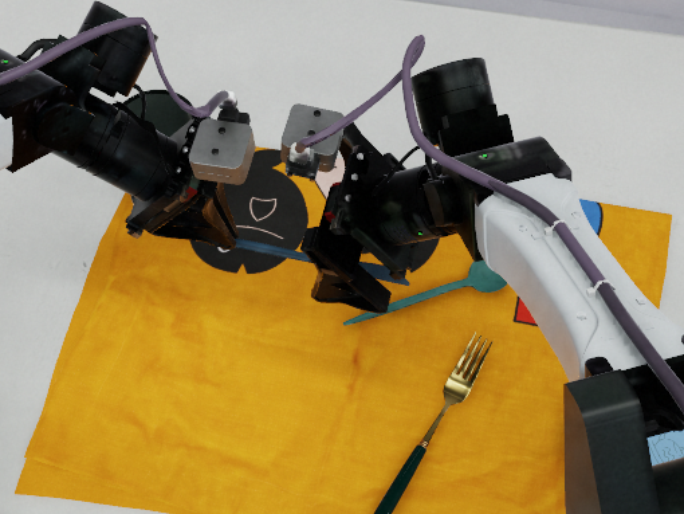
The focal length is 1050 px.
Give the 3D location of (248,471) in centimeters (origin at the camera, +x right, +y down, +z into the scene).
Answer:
(-8.7, 20.0, 97.2)

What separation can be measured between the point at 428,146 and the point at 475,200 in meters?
0.049

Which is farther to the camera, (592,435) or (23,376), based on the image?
(23,376)

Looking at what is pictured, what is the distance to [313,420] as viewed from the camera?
997 millimetres

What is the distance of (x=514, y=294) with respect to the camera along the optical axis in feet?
3.471

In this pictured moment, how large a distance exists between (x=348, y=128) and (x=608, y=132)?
1.402ft

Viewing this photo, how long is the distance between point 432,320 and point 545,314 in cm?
44.6

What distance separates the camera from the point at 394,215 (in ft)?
2.624

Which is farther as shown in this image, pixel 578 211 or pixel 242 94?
pixel 242 94

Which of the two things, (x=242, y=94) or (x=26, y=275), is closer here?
(x=26, y=275)

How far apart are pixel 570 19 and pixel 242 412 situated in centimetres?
61.6

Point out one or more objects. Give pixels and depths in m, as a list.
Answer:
- fork (451, 392): 1.005 m
- teal spoon (482, 281): 1.064 m

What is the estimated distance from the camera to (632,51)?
1.217 m

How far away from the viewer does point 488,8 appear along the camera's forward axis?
4.134 feet

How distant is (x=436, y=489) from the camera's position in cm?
95.9

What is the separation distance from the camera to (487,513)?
0.946m

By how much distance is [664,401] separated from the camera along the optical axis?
539mm

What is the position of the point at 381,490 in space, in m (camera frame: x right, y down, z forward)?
(0.036, 0.213, 0.960)
